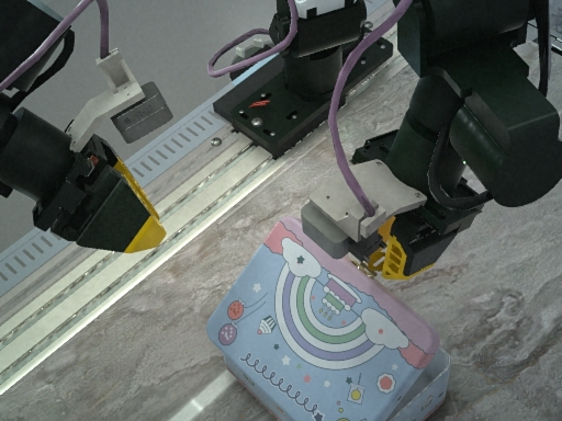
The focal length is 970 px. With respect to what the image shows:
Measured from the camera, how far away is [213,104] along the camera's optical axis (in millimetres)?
1077

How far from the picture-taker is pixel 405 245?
0.729m

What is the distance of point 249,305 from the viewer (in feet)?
2.659

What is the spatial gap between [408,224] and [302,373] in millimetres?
155

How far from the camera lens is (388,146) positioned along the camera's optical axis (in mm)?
766

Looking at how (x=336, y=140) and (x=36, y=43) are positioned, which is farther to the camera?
(x=36, y=43)

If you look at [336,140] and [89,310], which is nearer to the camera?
[336,140]

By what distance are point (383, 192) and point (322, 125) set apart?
0.379m

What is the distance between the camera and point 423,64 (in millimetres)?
641

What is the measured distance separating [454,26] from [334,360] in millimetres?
287

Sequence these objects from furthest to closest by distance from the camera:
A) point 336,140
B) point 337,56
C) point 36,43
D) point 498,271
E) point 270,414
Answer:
point 337,56, point 498,271, point 270,414, point 36,43, point 336,140

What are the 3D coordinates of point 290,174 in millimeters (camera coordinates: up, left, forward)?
(38, -10, 1026)

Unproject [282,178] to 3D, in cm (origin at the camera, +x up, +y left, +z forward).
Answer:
(3.4, -0.2, 102.4)

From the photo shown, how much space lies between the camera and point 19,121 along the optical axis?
2.338 ft

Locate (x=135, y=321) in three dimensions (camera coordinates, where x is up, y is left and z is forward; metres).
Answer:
(-0.106, 0.138, 0.925)

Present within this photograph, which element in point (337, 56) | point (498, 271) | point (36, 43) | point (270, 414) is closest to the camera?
point (36, 43)

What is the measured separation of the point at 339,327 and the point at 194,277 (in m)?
0.227

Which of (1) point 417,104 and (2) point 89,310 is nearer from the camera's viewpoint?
(1) point 417,104

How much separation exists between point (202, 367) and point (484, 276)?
0.282 meters

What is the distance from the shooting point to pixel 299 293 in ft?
2.594

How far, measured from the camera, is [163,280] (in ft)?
3.125

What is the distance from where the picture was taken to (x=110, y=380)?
2.911 feet
